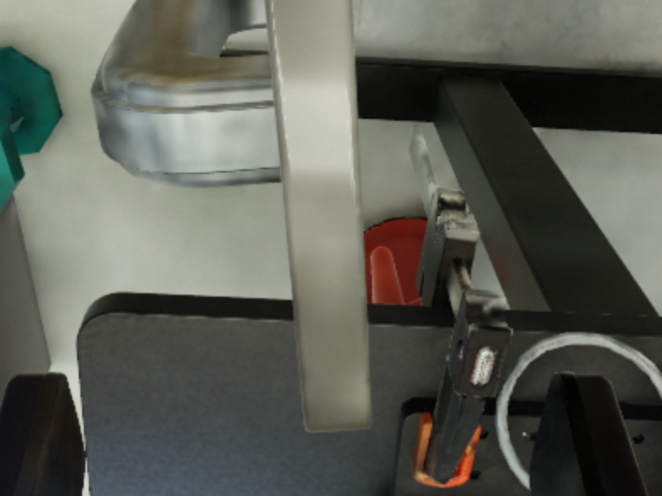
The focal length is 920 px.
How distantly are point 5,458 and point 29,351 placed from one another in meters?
1.114

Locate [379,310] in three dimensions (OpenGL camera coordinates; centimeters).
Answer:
(2.3, -3.0, -43.7)

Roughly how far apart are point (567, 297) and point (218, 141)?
0.517m

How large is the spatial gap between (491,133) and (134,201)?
0.483 metres

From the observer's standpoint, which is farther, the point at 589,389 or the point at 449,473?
the point at 449,473

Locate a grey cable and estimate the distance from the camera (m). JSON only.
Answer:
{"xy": [659, 386], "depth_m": 0.411}

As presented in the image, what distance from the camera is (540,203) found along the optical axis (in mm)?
754

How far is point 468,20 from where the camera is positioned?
3.532ft

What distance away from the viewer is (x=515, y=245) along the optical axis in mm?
697

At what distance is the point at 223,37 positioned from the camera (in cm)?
20.7

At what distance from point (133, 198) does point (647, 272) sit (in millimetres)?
680

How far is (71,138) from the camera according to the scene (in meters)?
1.119

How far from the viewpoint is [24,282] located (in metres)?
1.159

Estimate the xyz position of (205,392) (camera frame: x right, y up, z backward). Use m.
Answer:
(-0.060, -0.070, -0.440)

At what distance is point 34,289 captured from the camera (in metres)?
1.207

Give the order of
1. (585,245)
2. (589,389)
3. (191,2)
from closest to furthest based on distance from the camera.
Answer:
(589,389), (191,2), (585,245)

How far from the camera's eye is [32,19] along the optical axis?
1052 millimetres

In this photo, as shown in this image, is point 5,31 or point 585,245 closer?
point 585,245
